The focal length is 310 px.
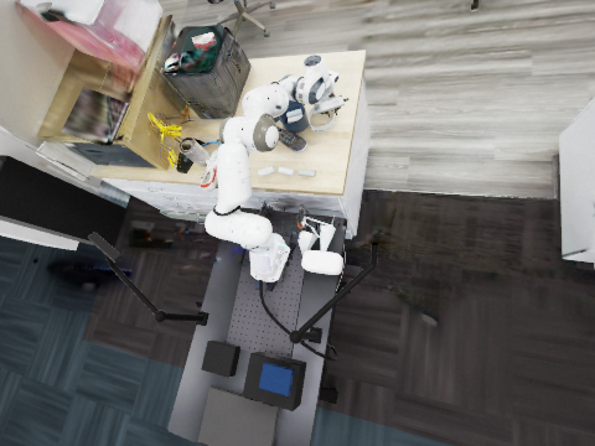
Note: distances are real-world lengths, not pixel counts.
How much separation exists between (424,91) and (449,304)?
5.237ft

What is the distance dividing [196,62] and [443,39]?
2059mm

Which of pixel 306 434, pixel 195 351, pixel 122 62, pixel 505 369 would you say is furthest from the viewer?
pixel 505 369

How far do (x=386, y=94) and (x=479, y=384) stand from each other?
2096 millimetres

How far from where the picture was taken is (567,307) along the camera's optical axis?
1.78m

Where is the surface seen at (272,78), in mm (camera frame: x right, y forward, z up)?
(-147, 1761, 813)

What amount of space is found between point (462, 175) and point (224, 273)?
5.626ft

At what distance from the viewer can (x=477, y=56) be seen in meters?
2.40

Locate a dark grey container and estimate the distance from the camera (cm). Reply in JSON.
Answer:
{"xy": [216, 74], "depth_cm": 149.6}

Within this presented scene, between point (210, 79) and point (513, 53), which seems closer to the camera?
point (210, 79)

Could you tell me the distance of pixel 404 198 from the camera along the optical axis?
2221 mm

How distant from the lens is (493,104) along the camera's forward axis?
2.25 m

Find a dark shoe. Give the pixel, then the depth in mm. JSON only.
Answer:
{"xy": [296, 141], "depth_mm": 1535}

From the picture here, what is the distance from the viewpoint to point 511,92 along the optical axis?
7.365 feet

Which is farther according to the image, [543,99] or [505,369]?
[543,99]

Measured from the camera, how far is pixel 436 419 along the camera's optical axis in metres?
1.78

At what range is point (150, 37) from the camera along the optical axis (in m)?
1.63

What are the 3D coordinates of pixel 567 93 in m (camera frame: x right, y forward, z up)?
(1.806, 2.137, 0.870)

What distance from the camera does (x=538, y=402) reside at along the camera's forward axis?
168.9cm
